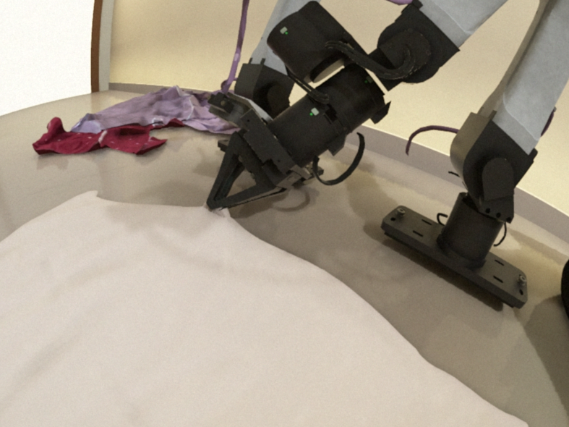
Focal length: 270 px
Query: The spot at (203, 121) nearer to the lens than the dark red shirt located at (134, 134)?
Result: No
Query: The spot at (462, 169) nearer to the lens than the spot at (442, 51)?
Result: No
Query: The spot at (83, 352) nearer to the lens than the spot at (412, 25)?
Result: Yes
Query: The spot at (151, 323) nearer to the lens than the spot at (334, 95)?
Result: Yes
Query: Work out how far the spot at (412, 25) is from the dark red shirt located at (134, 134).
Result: Approximately 62.8 cm.
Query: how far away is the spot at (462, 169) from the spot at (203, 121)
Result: Somewhere around 63.1 cm.
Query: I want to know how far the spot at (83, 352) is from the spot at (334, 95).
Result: Best guess: 28.4 cm.
